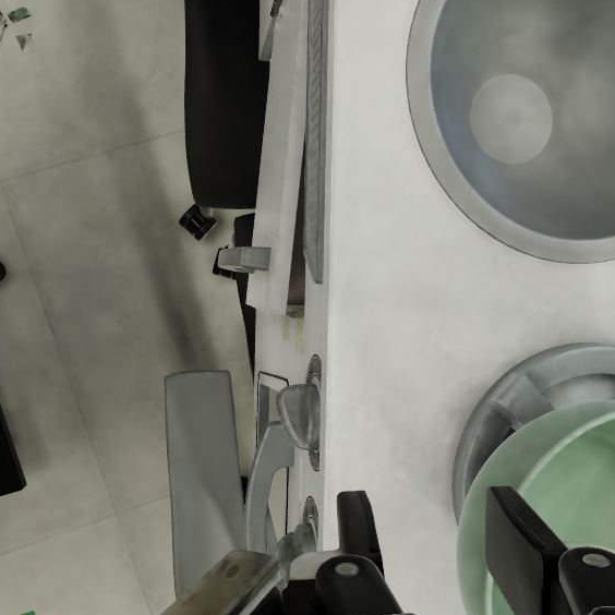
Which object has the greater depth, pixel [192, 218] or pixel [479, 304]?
pixel [192, 218]
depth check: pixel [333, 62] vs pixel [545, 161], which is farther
pixel [545, 161]
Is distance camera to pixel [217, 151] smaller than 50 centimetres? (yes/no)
No
